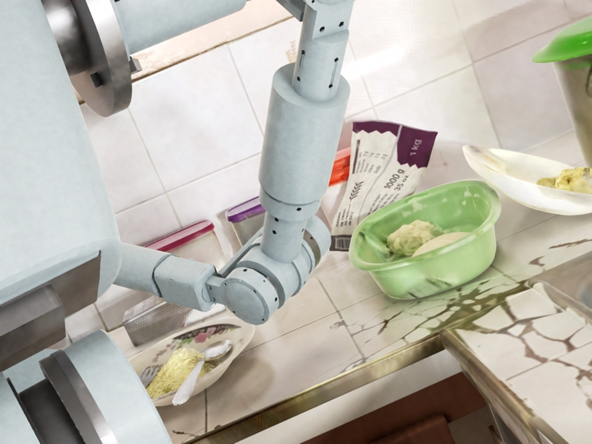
1. Depth check: is the green container at 463,204 in front of the green plastic lid at 570,41 from the camera's point of view? Yes or no?
no
2. how far the white oval dish at 517,184 from the surface at 229,57
[feet] Say it as you would aloud.
two feet
3. What distance separates the white oval dish at 517,184 from the camera (feet)? Say it as you would aloud.
three feet
4. How far into the scene is the surface at 185,140, counting from the camera (feet)? Say it as you would aloud.
five feet
5. How far apart are the surface at 348,348 and the surface at 467,125 in real space, point to point (feet)? Say it as you would aloud.
two feet
